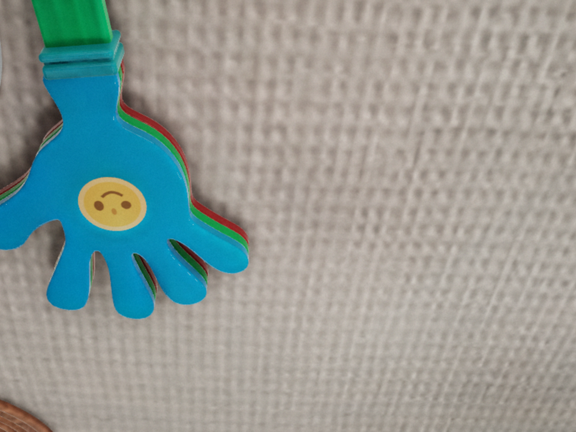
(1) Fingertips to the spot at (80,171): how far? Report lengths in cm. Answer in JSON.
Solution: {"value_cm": 23.2}
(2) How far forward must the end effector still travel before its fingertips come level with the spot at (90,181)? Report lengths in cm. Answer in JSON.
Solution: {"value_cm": 19.4}
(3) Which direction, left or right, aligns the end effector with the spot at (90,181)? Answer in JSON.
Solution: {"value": "left"}
